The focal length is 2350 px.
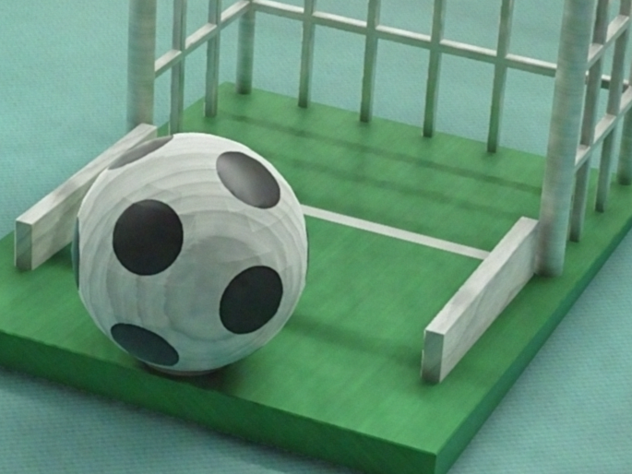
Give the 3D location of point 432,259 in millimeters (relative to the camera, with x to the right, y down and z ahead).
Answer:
(24, 5, 489)

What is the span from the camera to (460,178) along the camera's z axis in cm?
52.8

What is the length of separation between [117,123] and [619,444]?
0.17 meters

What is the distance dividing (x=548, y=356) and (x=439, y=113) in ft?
0.38

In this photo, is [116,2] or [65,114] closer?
[65,114]

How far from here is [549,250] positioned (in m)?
0.48

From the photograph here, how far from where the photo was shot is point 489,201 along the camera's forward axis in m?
0.52

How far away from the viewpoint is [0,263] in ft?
1.55

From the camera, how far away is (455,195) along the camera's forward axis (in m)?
0.52

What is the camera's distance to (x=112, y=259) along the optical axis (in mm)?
417

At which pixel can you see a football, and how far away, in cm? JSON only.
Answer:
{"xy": [196, 235], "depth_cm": 41.3}

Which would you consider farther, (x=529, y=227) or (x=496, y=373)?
(x=529, y=227)

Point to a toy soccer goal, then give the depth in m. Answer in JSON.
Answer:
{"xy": [396, 282], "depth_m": 0.478}

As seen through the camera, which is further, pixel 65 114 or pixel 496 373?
pixel 65 114

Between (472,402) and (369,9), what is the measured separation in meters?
0.14

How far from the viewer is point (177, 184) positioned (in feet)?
1.36

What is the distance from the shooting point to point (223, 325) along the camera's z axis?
0.42m

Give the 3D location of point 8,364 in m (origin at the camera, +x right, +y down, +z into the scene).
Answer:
(-0.059, 0.024, 0.449)

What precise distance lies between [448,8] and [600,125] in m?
0.14
